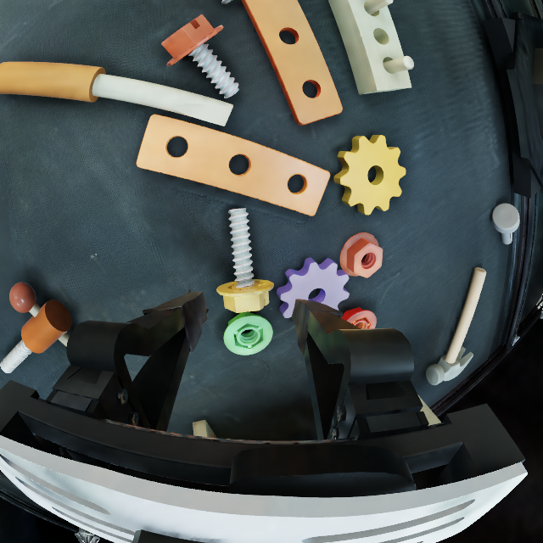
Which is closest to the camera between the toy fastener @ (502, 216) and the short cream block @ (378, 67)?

the short cream block

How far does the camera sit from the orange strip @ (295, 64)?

12.4 centimetres

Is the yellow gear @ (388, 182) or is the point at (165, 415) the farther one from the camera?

the yellow gear @ (388, 182)

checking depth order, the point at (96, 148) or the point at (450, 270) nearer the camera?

the point at (96, 148)

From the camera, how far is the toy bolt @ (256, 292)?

14.8 centimetres

